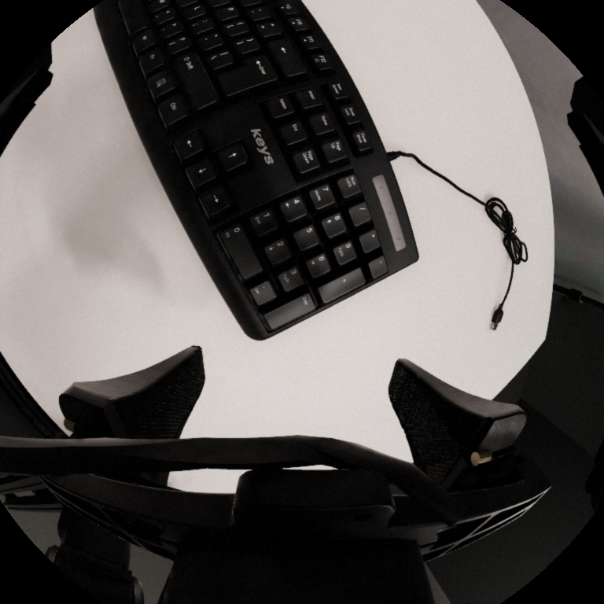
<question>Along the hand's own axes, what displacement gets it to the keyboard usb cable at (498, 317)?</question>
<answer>Right by 10.2in, down by 1.0in, forward by 5.1in.</answer>
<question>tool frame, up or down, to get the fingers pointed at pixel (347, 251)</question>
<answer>Up.</answer>
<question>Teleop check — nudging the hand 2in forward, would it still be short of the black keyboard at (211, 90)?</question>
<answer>No.</answer>
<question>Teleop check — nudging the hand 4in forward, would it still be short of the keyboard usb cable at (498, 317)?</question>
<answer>Yes.</answer>
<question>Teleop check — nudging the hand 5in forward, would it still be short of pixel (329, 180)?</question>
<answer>No.</answer>
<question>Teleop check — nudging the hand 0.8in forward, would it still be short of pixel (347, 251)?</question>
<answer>Yes.</answer>
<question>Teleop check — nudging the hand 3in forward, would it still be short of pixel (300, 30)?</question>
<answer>No.</answer>
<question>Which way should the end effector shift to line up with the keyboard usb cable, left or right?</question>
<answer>Right.</answer>
